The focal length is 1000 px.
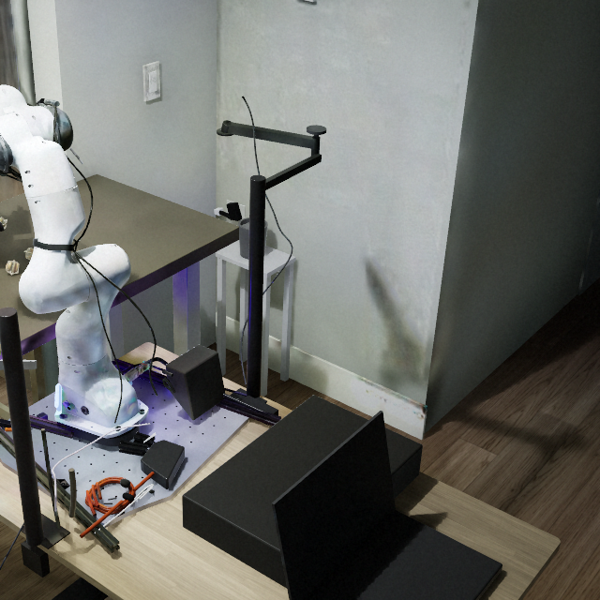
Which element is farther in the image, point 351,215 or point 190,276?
point 351,215

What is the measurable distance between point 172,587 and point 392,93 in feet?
5.738

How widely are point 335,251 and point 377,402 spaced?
578mm

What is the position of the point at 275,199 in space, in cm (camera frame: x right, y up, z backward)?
(-8.9, 35.9, -356.1)

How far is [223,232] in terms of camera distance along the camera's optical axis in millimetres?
2866

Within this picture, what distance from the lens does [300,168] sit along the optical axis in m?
2.312

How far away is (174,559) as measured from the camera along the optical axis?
1.993m

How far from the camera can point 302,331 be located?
3.732 metres

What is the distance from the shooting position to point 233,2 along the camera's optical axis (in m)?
3.336

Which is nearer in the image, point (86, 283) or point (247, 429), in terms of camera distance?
point (86, 283)

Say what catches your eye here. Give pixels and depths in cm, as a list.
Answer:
- orange cord (104, 509): 207.4 cm
- power brick (167, 456): 220.2 cm

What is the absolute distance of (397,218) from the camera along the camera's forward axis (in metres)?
3.264

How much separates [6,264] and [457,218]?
1397 mm

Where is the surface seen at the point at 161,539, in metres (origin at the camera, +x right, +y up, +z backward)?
(-0.282, -0.489, -2.039)

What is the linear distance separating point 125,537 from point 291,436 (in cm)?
41.9

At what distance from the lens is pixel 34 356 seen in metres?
2.915

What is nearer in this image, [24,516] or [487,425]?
[24,516]

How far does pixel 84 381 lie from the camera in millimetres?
2242
